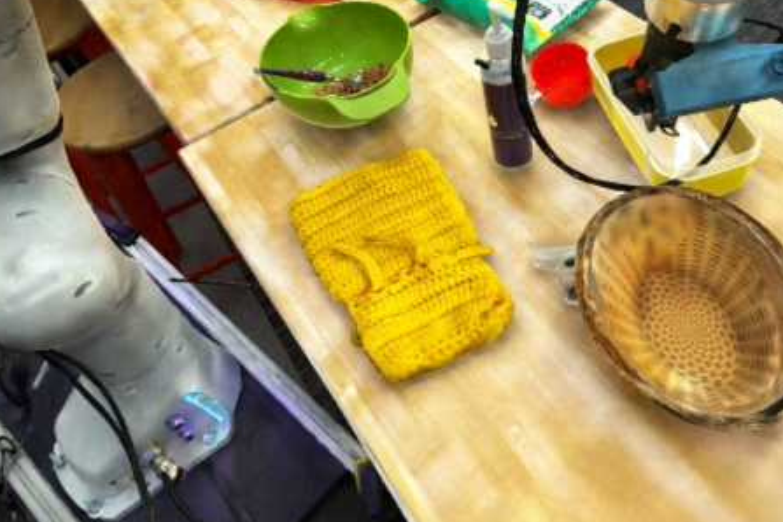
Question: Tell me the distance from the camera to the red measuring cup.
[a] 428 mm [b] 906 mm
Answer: b

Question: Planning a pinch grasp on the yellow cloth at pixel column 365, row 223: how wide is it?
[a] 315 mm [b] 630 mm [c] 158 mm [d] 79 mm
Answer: c

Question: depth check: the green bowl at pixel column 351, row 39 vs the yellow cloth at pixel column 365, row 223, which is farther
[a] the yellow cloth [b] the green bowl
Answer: b

